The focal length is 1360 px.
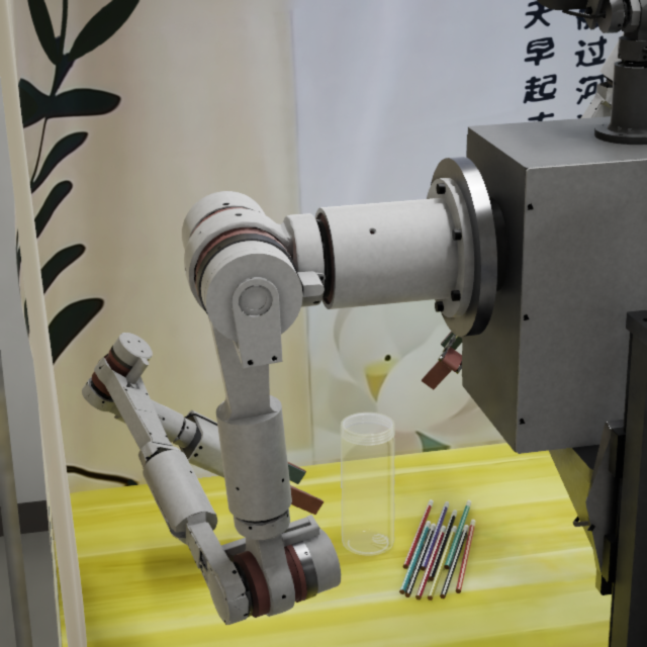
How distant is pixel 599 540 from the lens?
4.039ft

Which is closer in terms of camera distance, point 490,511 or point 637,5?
point 637,5

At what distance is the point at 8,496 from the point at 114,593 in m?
0.371

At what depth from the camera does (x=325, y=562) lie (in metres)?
1.446

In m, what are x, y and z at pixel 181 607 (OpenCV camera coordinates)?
(-0.178, 0.356, 1.713)

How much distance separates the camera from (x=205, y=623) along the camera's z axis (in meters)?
1.679

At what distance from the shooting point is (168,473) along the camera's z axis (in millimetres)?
1516

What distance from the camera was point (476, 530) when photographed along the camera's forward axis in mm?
1880

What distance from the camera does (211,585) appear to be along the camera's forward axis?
1435mm

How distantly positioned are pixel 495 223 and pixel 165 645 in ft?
2.334

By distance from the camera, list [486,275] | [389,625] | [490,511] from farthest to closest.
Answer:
[490,511] > [389,625] > [486,275]

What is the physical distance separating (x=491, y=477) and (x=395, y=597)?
358 millimetres

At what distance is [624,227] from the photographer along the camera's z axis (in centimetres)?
120.9

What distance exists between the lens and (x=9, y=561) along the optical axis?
208.3cm

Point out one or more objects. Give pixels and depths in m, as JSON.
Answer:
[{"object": "red striped pencil", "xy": [437, 543], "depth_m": 1.832}, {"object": "black pencil", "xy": [452, 565], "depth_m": 1.781}, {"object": "clear plastic jar lid", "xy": [375, 428], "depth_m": 1.771}]

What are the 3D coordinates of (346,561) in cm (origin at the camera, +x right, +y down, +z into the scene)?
(3.0, 31.5, 180.8)

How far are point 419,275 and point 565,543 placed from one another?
2.451 ft

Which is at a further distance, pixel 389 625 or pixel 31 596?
pixel 31 596
